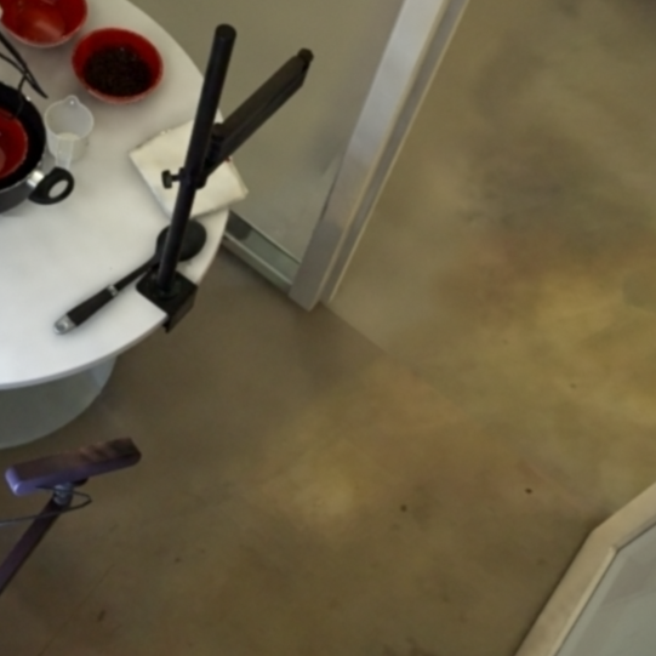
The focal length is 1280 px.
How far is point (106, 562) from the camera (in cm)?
273.8
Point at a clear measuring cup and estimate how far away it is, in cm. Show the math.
Position in the image: (69, 136)
Opposite edges: (65, 98), (74, 160)
Size in pixels = sqrt((74 - 65)^2 + (160 - 98)^2) = 63 px
True size ≈ 10.9 cm
Distance = focal length * true size / size in pixels = 1280 * 10.9 / 63 = 221.5 cm
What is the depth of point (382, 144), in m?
2.53
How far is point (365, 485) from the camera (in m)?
3.00
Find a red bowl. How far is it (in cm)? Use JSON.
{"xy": [41, 13], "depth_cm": 240.5}
